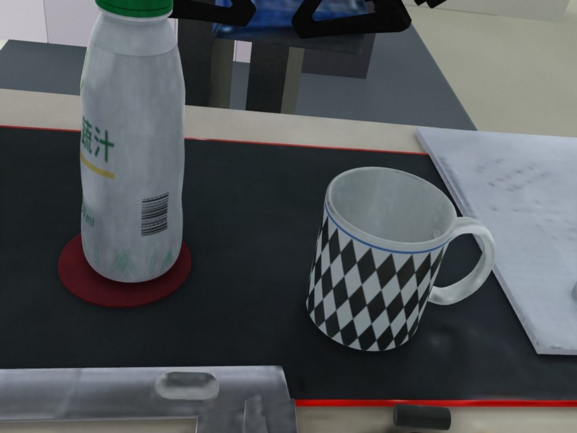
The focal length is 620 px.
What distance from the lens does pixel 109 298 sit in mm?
397

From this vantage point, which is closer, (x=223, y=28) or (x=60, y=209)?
(x=223, y=28)

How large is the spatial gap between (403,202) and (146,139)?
170mm

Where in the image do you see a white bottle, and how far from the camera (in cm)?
(144,233), 38.3 cm

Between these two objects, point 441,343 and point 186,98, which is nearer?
point 441,343

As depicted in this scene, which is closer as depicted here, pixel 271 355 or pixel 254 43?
pixel 271 355

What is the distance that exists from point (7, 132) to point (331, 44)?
0.988 feet

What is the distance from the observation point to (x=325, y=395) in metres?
0.361

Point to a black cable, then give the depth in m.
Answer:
(420,412), 0.346 m

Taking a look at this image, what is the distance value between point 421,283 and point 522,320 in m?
0.115

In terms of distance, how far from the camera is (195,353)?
1.227ft

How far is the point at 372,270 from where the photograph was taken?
350 mm

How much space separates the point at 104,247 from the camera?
387 mm

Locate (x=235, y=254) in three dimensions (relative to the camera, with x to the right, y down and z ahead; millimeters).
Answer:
(-38, 28, 451)

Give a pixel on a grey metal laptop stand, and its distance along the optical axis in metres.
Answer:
(45,398), 0.333 metres

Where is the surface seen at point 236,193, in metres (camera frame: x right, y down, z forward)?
(-0.043, -0.019, 0.513)

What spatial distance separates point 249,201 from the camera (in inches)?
19.93

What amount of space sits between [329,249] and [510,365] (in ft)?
0.480

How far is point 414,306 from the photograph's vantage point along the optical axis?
1.231ft

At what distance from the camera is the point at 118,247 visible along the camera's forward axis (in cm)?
38.5
